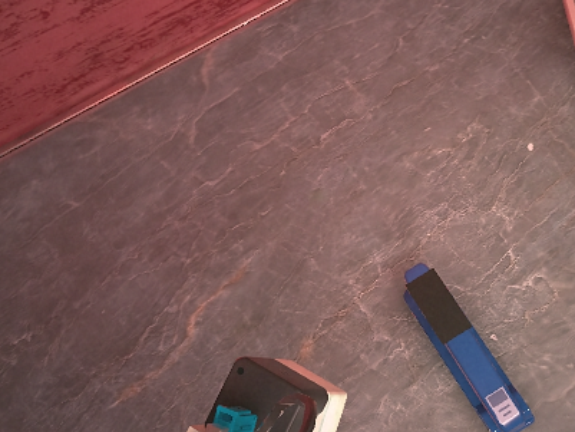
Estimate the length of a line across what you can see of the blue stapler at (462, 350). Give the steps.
Actual span ≈ 3.7 cm
Edges: (444, 363), (481, 339)
Span in pixels = √((481 - 444)² + (363 - 339)²) = 44 px
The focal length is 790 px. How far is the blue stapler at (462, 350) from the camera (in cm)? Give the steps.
Distance = focal length · actual span / span in pixels = 790 · 3.7 / 44 = 66.4 cm
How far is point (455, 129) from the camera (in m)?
0.745
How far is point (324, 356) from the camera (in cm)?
68.9
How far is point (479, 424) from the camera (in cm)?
64.6
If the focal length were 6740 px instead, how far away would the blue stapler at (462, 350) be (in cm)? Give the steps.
Distance = focal length · actual span / span in pixels = 6740 · 3.7 / 44 = 566.8 cm
